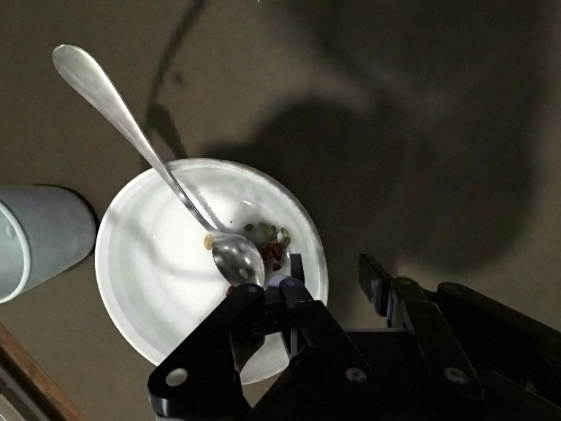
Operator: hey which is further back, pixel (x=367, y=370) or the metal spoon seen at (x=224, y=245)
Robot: metal spoon seen at (x=224, y=245)
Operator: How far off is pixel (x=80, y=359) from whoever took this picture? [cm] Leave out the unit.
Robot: 28.6
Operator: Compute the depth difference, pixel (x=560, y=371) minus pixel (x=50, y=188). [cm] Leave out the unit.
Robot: -15.2
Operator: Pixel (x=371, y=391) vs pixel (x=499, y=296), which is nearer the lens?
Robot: pixel (x=371, y=391)
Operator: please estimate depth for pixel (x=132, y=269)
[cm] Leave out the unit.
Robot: 20.3
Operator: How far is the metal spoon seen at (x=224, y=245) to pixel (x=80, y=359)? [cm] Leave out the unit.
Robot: 24.3
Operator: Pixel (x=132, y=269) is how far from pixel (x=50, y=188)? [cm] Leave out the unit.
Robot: 11.0
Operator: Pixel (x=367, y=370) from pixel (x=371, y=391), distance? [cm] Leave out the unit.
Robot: 0.6
